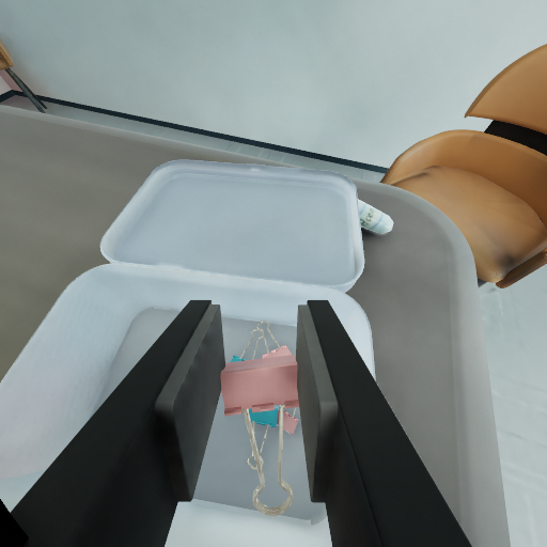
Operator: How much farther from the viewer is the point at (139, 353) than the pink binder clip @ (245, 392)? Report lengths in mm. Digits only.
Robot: 149
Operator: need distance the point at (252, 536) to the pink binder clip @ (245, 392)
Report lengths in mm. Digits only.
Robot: 133
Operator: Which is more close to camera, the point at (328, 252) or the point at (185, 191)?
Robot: point at (328, 252)
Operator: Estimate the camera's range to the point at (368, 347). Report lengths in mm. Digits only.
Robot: 149
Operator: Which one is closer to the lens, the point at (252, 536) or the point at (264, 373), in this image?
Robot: point at (264, 373)
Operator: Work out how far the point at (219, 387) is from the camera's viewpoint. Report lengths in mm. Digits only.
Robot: 70
